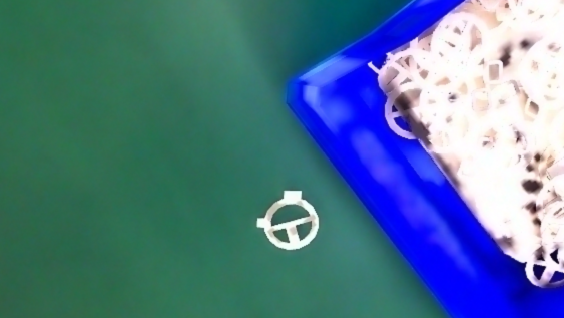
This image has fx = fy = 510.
* **the white ring - width:** 16 mm
